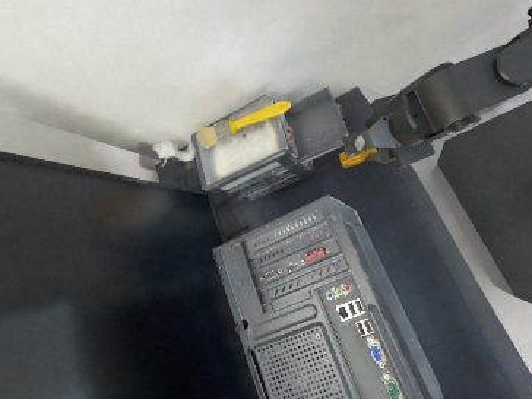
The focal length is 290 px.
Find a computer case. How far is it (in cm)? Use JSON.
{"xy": [317, 331], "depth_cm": 32.4}
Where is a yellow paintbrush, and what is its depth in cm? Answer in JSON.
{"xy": [218, 132], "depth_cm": 55.6}
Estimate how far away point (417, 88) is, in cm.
34.0
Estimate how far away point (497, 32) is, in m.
0.722
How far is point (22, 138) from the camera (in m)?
0.404
